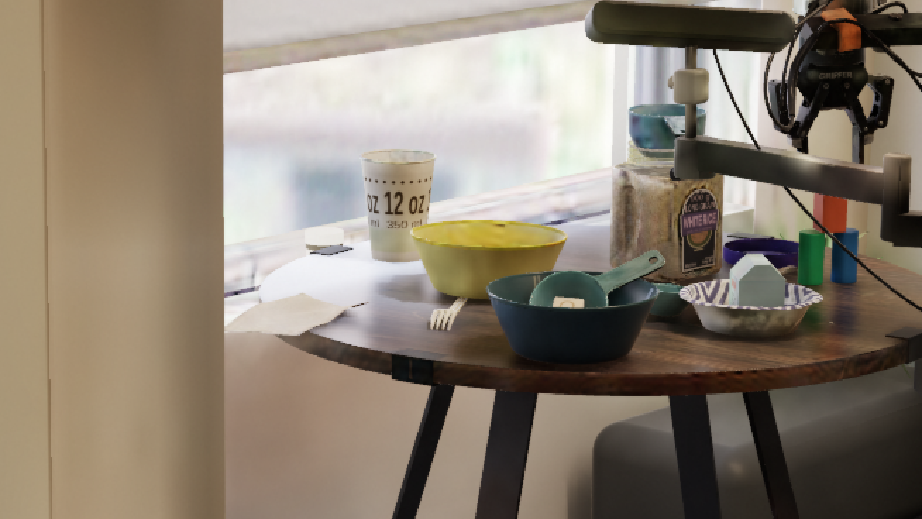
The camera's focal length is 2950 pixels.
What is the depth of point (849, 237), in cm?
333.9
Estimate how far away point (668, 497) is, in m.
4.38
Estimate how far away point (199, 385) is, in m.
1.50
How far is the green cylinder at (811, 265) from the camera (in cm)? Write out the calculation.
True size ≈ 6.4 cm
Opposite edges: (811, 230), (811, 286)
Apparent size = 286 - 230 = 56 px
Depth = focal length · true size / apparent size = 2950 · 6.4 / 56 = 337.1 cm
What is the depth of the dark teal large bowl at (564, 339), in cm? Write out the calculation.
True size ≈ 15.0 cm
Opposite edges: (494, 311), (642, 326)
Apparent size = √((642 - 494)² + (326 - 311)²) = 149 px
Depth = focal length · true size / apparent size = 2950 · 15.0 / 149 = 297.0 cm
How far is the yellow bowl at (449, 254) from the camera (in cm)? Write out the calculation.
True size ≈ 15.0 cm
Opposite edges: (421, 259), (556, 259)
Apparent size = 556 - 421 = 135 px
Depth = focal length · true size / apparent size = 2950 · 15.0 / 135 = 327.8 cm
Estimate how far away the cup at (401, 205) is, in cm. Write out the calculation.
True size ≈ 7.4 cm
Opposite edges: (366, 205), (429, 205)
Apparent size = 429 - 366 = 63 px
Depth = focal length · true size / apparent size = 2950 · 7.4 / 63 = 346.5 cm
